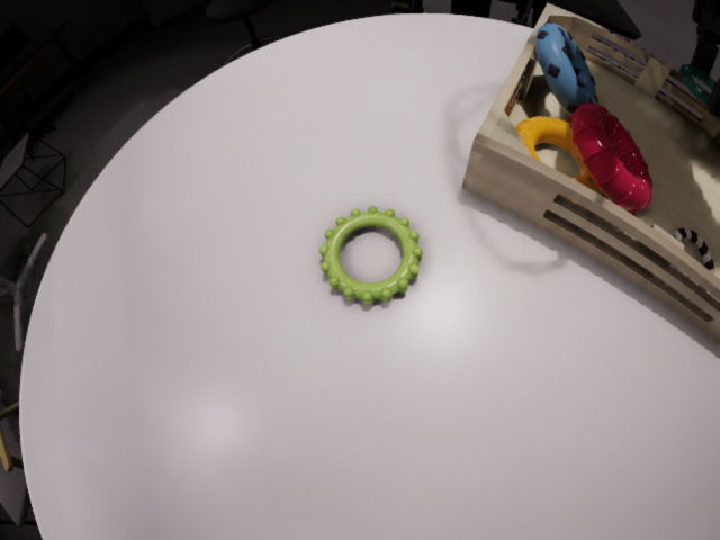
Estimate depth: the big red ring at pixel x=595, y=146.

Approximately 18.2 centimeters

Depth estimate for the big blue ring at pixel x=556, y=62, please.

Approximately 20.1 centimeters

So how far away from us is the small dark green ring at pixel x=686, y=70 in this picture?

Approximately 15.7 centimeters

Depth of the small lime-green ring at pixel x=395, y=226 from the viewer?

Approximately 22.2 centimeters

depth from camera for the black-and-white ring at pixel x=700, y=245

Approximately 18.9 centimeters

